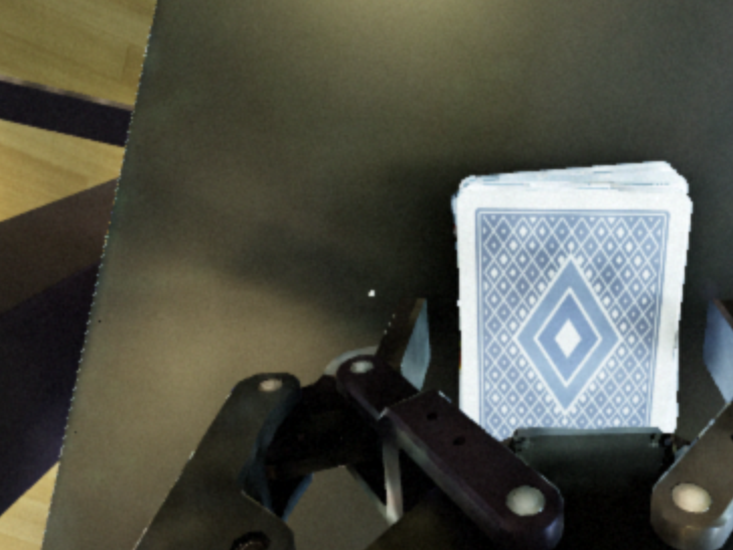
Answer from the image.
Seen from the camera, the point at (498, 422) lies at a depth of 0.18 meters.
When the point at (164, 506) and the point at (629, 182) are compared by distance to the camera, the closer is the point at (164, 506).
Comparing the point at (587, 162) and the point at (35, 409), the smaller distance from the camera belongs to the point at (587, 162).
As the crow flies, the point at (158, 454) to the point at (498, 422) is 0.12 meters.
The point at (158, 454) is at a depth of 0.24 meters.
The distance separating the point at (35, 409) and the point at (629, 182) is roughly 0.37 meters.
The segment joining the point at (550, 339) and the point at (164, 506) has a length of 0.10 meters.
